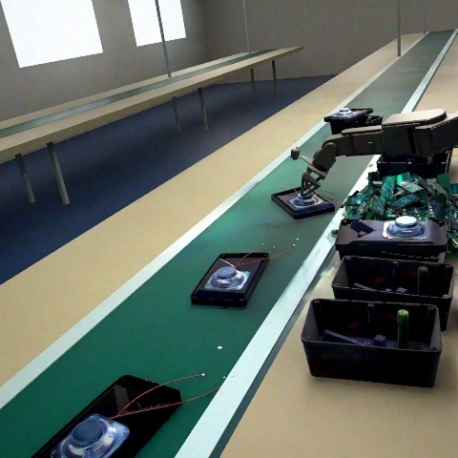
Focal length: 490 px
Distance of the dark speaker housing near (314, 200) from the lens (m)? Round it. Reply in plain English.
In this image, the depth of the dark speaker housing near (314, 200) is roughly 1.6 m.

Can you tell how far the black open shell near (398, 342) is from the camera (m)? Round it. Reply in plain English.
The camera sees the black open shell near (398, 342) at a depth of 0.9 m.

